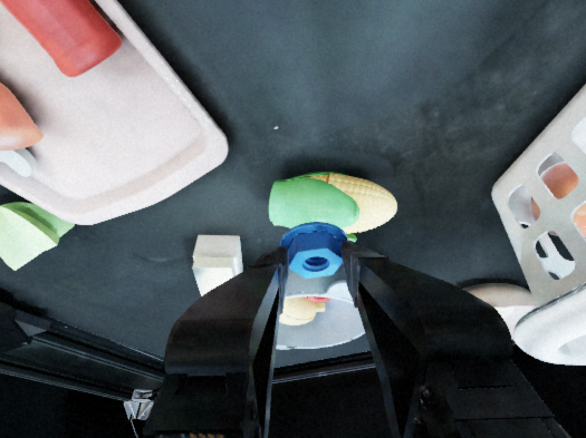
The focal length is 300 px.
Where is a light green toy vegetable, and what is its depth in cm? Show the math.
Pixel: (40, 231)
Edge pixels: (14, 202), (43, 251)
Span in the image = sqrt((43 - 14)**2 + (251 - 202)**2) = 57 px
Physical span ~ 4.0 cm
Depth = focal length * physical span / span in the image = 300 * 4.0 / 57 = 21.1 cm
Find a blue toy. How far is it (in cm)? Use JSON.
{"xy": [320, 245], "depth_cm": 13.6}
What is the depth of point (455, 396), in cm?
6.1
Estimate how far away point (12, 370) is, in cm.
45.8
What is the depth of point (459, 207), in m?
0.239
